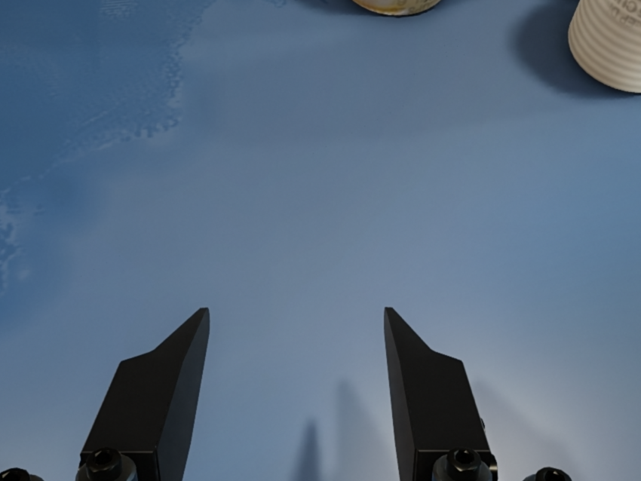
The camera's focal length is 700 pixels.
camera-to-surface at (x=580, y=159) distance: 29 centimeters.
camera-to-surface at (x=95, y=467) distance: 11 centimeters.
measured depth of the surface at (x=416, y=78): 31 centimeters.
